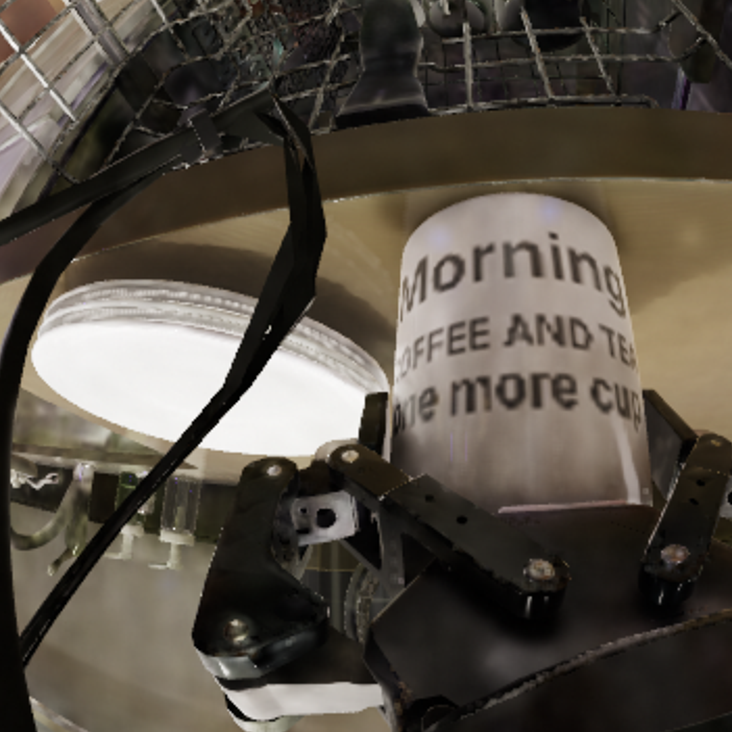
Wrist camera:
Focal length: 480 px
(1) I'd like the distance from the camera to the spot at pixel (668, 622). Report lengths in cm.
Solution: 6 centimeters
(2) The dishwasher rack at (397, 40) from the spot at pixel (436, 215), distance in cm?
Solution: 27 centimeters
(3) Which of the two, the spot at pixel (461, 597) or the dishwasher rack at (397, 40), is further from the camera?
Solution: the dishwasher rack at (397, 40)
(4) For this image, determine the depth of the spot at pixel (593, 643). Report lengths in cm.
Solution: 6 centimeters
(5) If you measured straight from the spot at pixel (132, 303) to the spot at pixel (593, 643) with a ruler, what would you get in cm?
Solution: 18 centimeters
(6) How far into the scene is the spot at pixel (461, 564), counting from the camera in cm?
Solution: 8 centimeters
